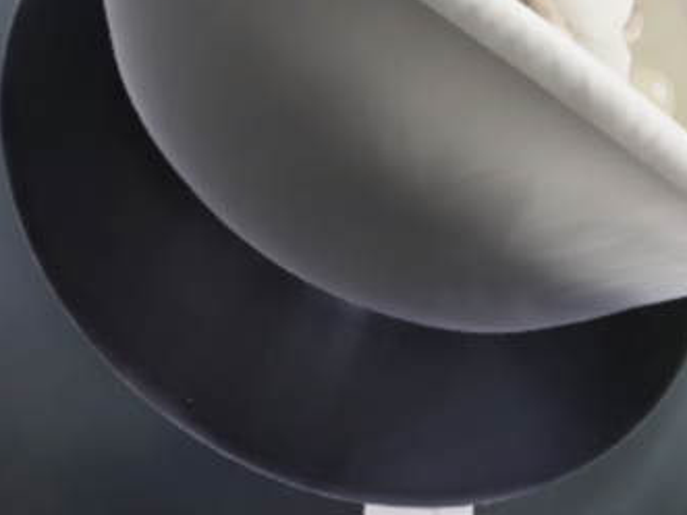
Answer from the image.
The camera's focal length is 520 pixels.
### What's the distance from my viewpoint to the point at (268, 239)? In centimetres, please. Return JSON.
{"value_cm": 8.6}

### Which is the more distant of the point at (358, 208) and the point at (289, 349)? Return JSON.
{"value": "point at (289, 349)"}

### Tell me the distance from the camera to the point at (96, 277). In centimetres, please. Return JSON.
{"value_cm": 9.9}

